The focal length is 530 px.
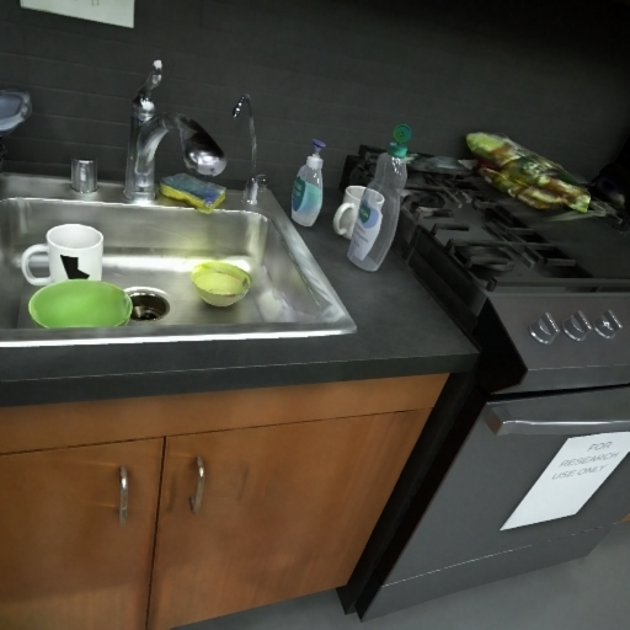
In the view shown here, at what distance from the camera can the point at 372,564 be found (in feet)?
3.82

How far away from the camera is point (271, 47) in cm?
104.0

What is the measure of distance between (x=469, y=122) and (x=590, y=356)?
0.72 m

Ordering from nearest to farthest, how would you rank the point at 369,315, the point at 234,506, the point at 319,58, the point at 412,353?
1. the point at 412,353
2. the point at 369,315
3. the point at 234,506
4. the point at 319,58

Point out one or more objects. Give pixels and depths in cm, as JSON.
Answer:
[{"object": "cabinet door", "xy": [220, 517], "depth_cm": 91.0}, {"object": "white mug", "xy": [73, 245], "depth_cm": 93.6}, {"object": "yellow dish", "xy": [219, 275], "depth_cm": 104.5}, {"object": "tap spout", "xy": [198, 159], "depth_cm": 73.1}, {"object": "dish soap bottle", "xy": [390, 176], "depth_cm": 87.0}]

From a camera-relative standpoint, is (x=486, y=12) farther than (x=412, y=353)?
Yes

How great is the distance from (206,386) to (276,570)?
0.60 m

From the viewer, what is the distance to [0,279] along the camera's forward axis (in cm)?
88.8

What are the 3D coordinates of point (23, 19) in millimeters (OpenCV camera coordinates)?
(-486, -494, 885)

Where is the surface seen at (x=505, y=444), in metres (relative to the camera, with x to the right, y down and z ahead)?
(0.334, 0.228, 0.931)

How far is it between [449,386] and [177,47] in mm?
792

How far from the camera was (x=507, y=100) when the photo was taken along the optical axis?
129.1 cm

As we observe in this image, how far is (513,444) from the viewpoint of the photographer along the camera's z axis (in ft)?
3.09

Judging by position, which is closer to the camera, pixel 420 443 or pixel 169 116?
pixel 169 116

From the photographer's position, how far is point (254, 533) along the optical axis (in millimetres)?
976

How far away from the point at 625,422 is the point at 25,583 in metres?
1.01

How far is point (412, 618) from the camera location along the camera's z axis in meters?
1.35

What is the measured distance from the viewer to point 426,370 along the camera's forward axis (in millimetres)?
812
